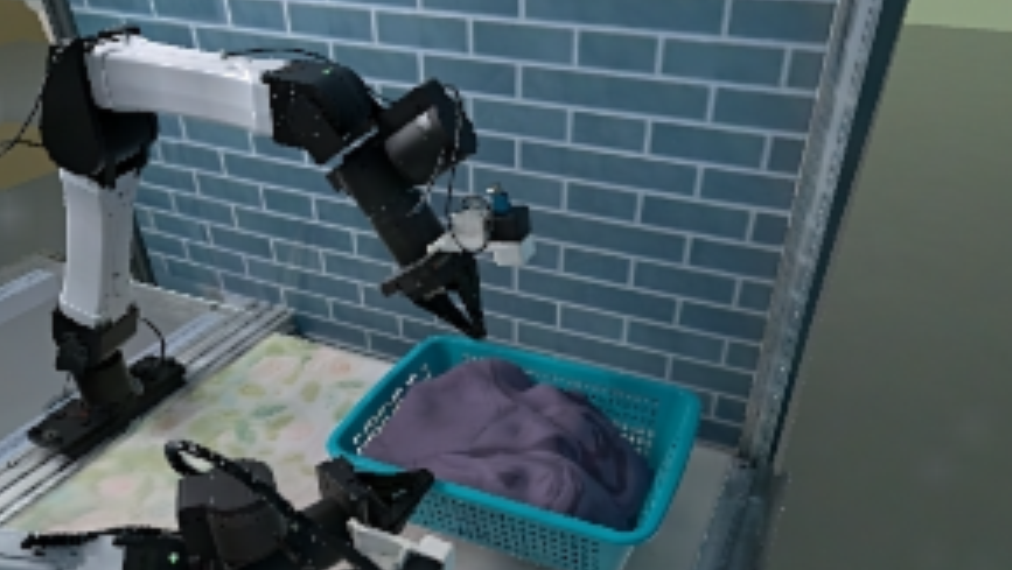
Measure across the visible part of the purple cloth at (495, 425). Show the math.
True span ~ 28.5 cm
Edge pixels: (403, 399), (650, 471)
Apparent span = sqrt((650 - 403)**2 + (471 - 399)**2) = 257 px
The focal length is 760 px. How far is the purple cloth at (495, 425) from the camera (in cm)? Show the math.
Depth = focal length * true span / apparent span = 760 * 28.5 / 257 = 84.3 cm
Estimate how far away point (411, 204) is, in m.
0.689
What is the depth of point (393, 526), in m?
0.677
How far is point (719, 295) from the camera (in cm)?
89.1
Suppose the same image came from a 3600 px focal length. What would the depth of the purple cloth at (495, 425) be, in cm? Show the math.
Depth = focal length * true span / apparent span = 3600 * 28.5 / 257 = 399.2 cm
